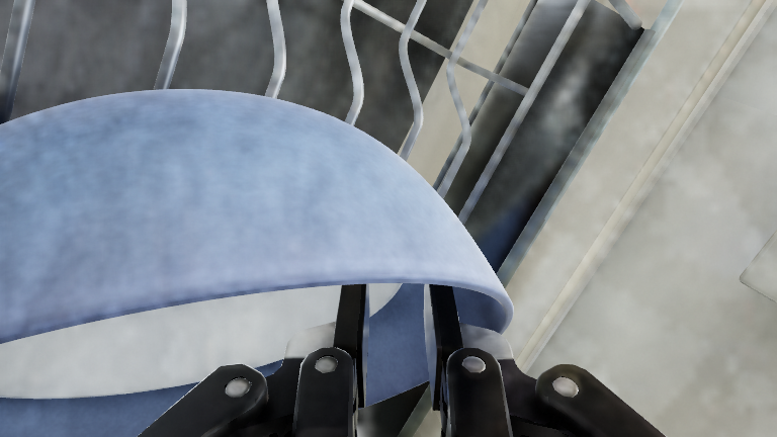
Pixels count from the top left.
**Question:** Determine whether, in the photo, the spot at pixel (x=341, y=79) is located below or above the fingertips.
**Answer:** Above.

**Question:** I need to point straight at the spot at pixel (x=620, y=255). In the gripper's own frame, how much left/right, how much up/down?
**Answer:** 0.143 m to the right / 0.075 m down.

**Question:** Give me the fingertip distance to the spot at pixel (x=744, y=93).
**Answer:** 0.241 m.

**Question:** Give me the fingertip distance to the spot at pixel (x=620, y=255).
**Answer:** 0.209 m.

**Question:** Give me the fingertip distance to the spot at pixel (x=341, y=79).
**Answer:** 0.116 m.

